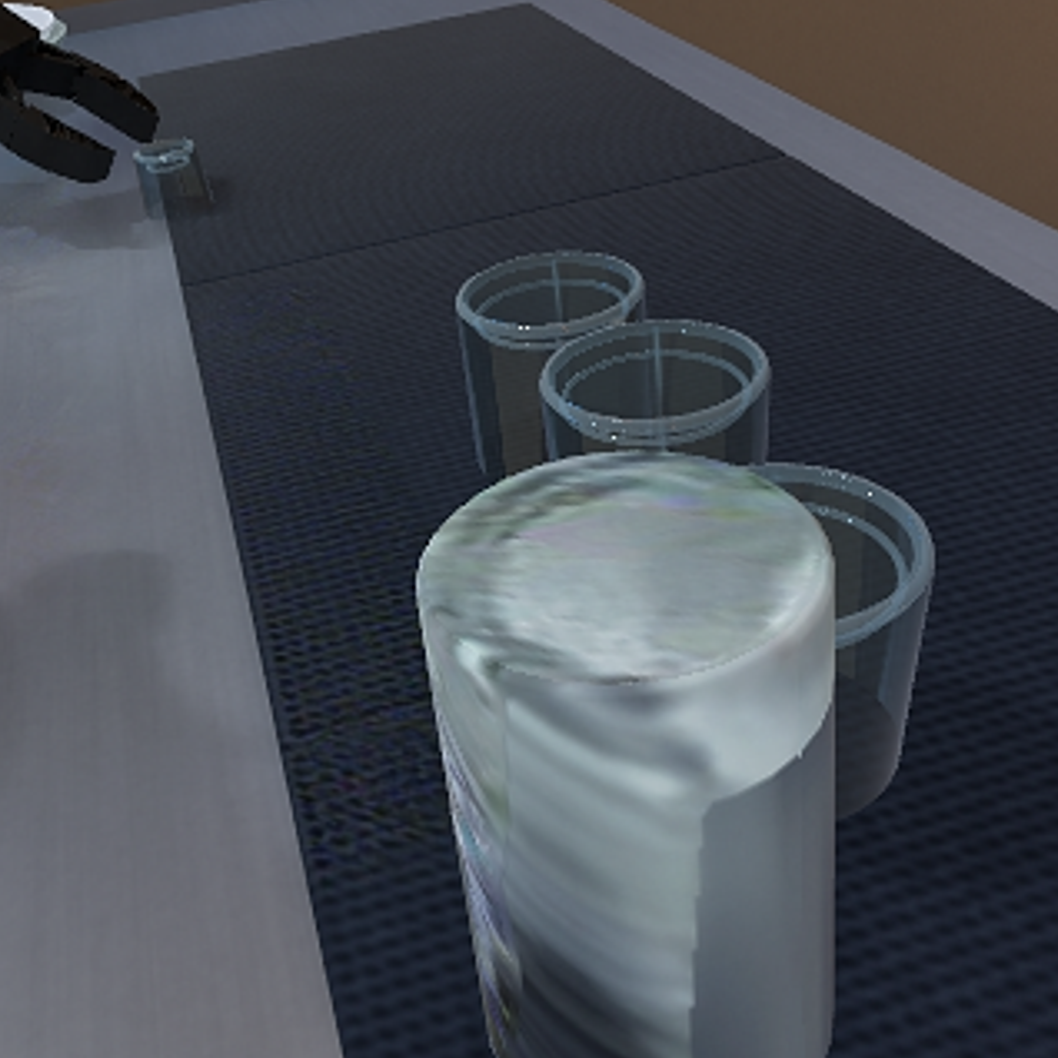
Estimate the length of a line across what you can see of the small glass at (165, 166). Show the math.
Actual size: about 6.0 cm
Edges: (157, 139), (182, 215)
Size in the image = sqrt((182 - 157)^2 + (215 - 139)^2) = 80 px
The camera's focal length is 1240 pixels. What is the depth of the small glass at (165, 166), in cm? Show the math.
Distance from the camera = focal length * actual size / size in the image = 1240 * 6.0 / 80 = 93.0 cm
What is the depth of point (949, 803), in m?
0.375
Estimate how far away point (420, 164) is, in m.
0.926
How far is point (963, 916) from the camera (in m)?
0.342
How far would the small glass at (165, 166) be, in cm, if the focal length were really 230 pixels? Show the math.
Distance from the camera = focal length * actual size / size in the image = 230 * 6.0 / 80 = 17.2 cm
